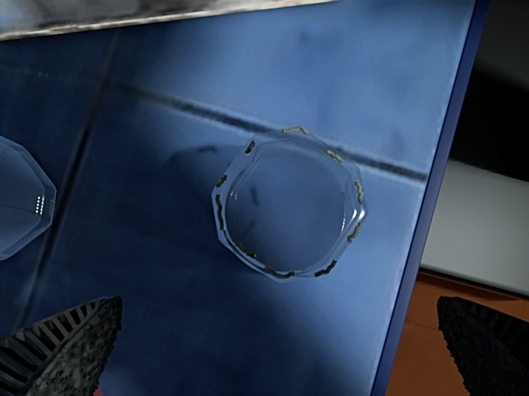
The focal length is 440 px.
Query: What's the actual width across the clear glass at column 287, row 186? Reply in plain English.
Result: Maybe 0.060 m.
